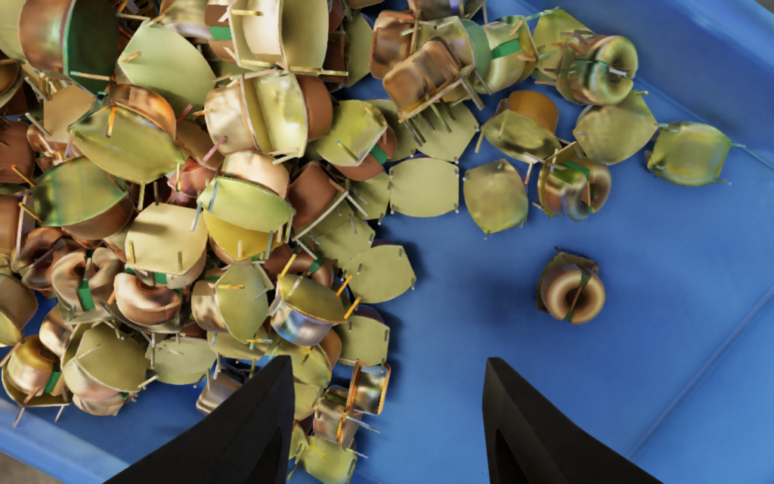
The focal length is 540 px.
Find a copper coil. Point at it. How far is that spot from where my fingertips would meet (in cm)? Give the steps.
Where the fingertips would meet: pixel (388, 378), depth ≈ 11.8 cm
Copper coil: pixel (557, 291), depth ≈ 24.0 cm
Ahead = object depth − fingertip depth = 24.0 − 11.8 = 12.2 cm
Right of the fingertips ≈ 7.6 cm
Down from the fingertips ≈ -0.8 cm
Straight-line distance = √(ahead² + right² + down²) = √(12.2² + 7.6² + (-0.8)²) = 14.4 cm
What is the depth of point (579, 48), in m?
0.212
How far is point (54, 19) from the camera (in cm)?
16.1
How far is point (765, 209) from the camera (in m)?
0.255
